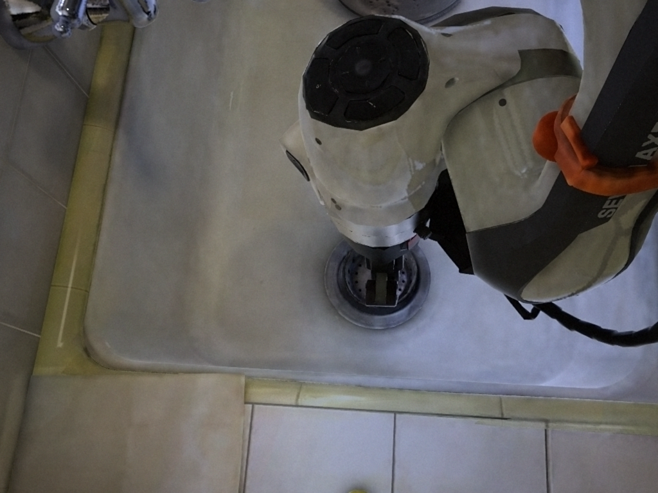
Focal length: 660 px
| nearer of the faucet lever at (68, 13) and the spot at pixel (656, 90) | spot at pixel (656, 90) |
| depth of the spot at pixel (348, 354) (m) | 0.695 |
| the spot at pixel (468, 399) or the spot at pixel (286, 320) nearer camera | spot at pixel (468, 399) |
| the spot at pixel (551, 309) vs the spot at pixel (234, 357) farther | spot at pixel (234, 357) |
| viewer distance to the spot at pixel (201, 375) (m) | 0.515 |
